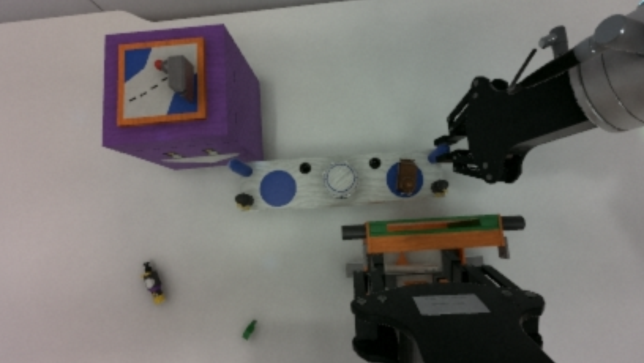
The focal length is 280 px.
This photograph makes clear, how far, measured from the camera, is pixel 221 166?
378 mm

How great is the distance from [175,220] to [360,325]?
1.041 feet

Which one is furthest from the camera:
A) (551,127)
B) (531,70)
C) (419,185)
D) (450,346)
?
(531,70)

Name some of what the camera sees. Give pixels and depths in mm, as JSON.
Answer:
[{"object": "box", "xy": [237, 123], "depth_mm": 292}, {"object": "igloo", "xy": [340, 182], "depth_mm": 284}, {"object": "map", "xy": [138, 60], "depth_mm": 279}, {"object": "walrus", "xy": [403, 172], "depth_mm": 294}, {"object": "long whitish-grey board", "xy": [280, 191], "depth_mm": 320}]

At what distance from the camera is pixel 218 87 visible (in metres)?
0.273

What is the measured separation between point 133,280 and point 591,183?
1.932ft

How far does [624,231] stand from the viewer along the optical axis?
0.313m

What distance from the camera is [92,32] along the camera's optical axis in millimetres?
429

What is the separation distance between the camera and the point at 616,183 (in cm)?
32.3

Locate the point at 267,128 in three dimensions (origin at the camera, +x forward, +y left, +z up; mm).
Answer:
(380, 70, 69)

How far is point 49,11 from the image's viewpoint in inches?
17.23

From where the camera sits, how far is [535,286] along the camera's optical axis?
314mm

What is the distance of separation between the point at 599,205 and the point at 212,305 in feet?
1.631

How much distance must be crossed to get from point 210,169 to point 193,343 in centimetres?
21.4

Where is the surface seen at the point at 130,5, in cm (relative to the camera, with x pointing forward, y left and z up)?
(43.4, 27.3, 25.2)

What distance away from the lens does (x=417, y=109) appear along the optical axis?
0.364 m

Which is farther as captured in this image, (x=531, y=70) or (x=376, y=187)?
(x=531, y=70)

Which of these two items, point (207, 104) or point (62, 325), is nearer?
point (207, 104)
